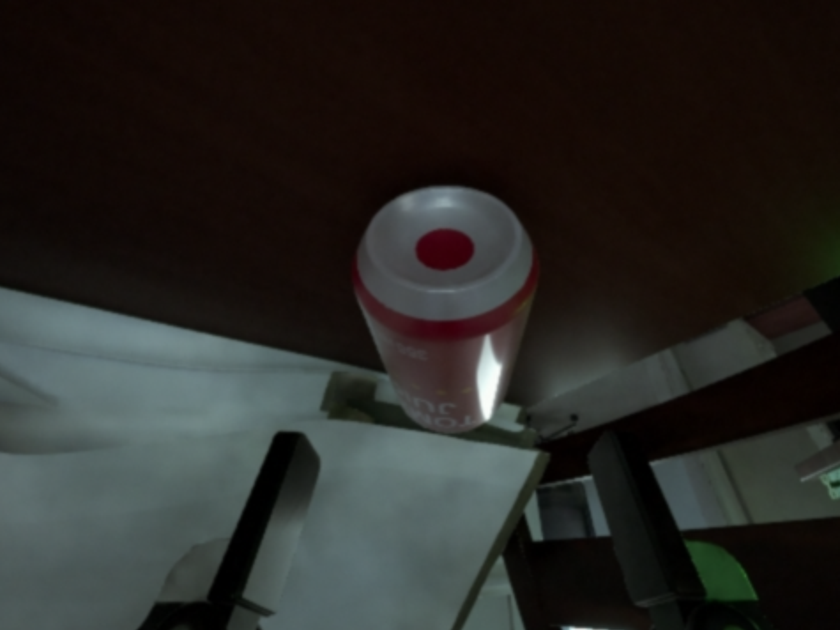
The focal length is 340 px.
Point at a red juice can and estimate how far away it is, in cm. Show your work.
Pixel: (469, 264)
Edge pixels: (352, 280), (523, 329)
Size in pixels = sqrt((523 - 352)^2 + (329 - 280)^2) = 178 px
Physical size: about 6.0 cm
Depth = focal length * physical size / size in pixels = 340 * 6.0 / 178 = 11.5 cm
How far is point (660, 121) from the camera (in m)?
0.114
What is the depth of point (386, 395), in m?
0.260
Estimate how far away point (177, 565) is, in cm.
7.2
